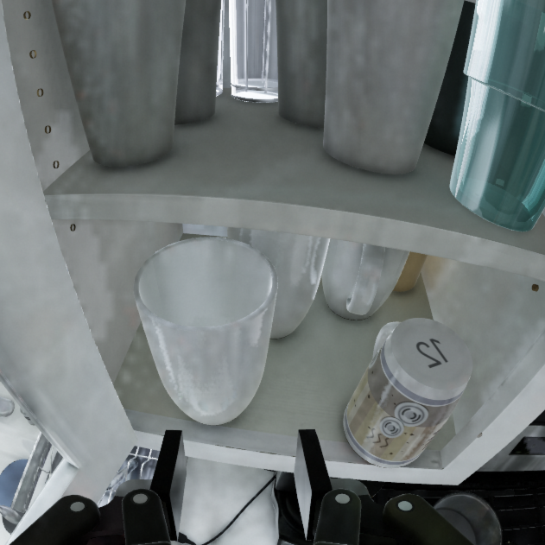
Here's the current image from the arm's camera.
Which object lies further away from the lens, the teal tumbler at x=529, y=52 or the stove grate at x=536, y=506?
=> stove grate
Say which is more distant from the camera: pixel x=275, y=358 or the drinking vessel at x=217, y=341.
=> pixel x=275, y=358
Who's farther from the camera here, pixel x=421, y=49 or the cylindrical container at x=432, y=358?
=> cylindrical container at x=432, y=358
